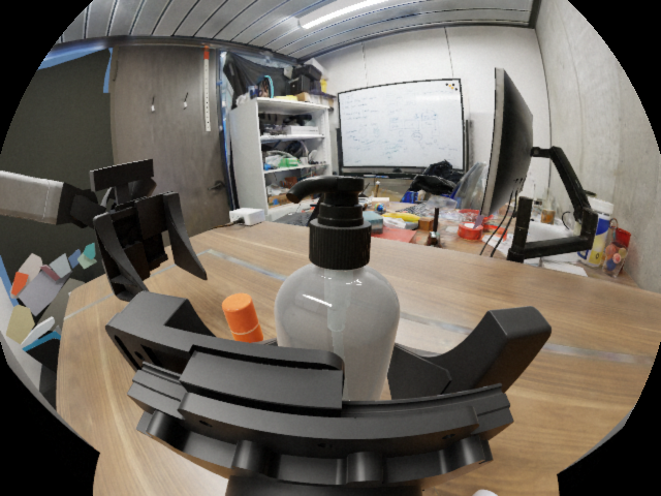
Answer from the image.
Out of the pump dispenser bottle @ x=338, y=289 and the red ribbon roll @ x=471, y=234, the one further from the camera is the red ribbon roll.
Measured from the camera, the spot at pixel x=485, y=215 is 50.7 cm away.
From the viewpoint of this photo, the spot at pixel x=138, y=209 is 21.7 cm away.
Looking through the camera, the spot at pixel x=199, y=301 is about 37.0 cm away.
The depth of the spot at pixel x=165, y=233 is 161.0 cm.
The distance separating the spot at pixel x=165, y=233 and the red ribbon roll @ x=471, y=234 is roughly 203.9 cm.
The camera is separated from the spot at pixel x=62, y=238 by 86.2 cm.
